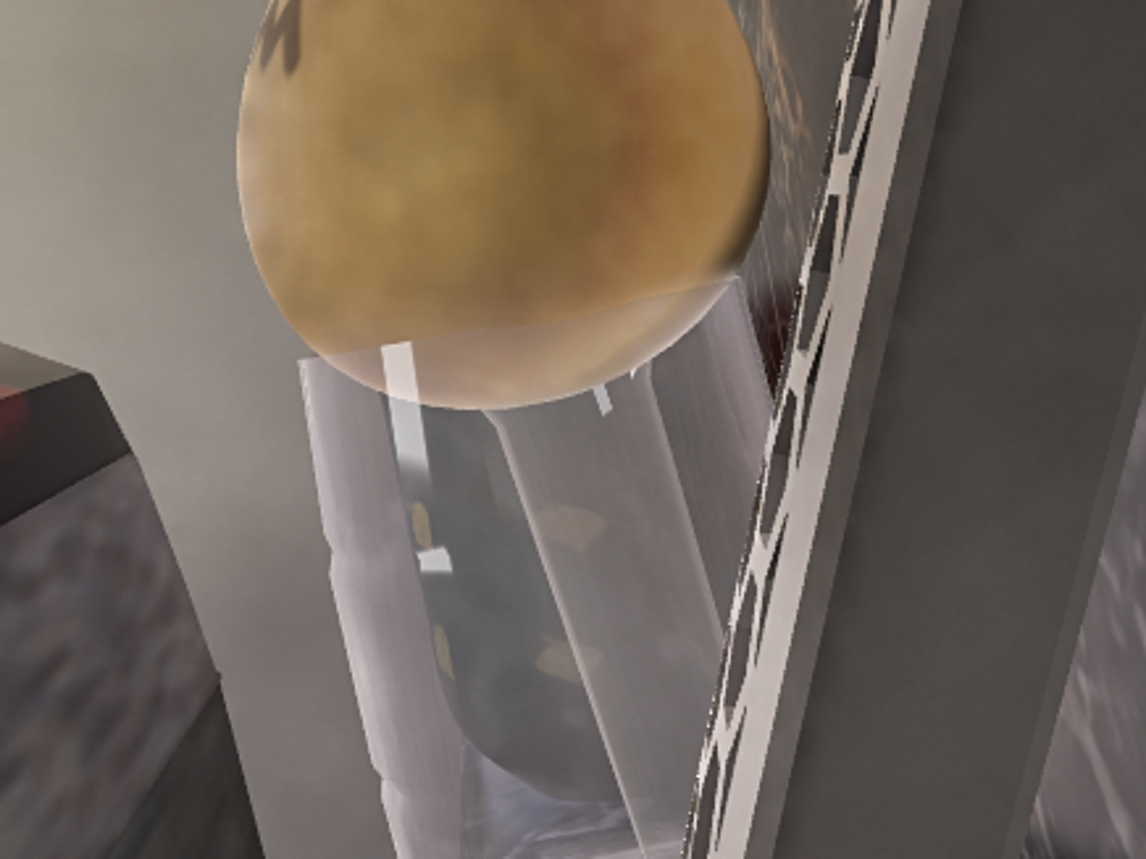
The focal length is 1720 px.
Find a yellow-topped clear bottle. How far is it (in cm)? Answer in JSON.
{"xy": [587, 137], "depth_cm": 35.1}
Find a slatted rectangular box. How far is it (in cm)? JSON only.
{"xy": [1060, 214], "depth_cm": 10.6}
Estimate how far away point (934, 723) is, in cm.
11.5
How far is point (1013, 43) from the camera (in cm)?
10.4
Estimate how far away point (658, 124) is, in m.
0.357
